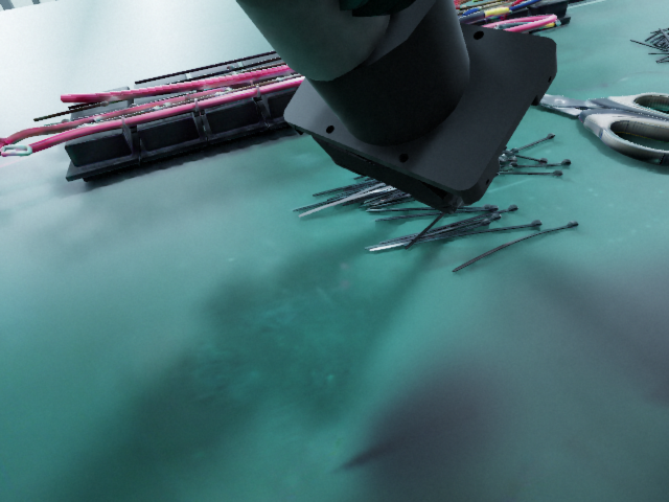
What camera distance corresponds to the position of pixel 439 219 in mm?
266

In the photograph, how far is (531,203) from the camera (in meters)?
0.274

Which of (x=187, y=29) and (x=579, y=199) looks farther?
(x=187, y=29)

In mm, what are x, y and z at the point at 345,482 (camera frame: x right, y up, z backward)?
(4, -92, -169)

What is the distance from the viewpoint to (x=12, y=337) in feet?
0.784

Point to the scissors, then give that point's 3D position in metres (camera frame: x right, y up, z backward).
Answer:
(653, 128), at (0.226, 0.087, -0.302)

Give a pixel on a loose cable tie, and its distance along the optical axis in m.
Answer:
(573, 223), 0.254 m

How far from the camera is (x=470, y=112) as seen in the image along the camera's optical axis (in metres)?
0.160

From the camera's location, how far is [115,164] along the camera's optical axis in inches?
13.17

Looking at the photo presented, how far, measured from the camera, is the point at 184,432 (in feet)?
0.624

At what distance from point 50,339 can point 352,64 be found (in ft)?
0.722

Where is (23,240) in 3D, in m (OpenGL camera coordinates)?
(-0.219, 0.008, -0.300)

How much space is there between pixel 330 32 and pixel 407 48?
3.7 cm

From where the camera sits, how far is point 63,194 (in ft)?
1.106

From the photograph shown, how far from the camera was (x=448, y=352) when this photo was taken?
20.5cm

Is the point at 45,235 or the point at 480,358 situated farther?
the point at 45,235

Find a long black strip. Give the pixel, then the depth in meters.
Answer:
(245, 118), 0.353 meters

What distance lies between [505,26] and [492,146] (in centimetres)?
32.0

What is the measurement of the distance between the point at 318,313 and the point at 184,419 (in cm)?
8.2

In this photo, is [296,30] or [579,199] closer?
[296,30]
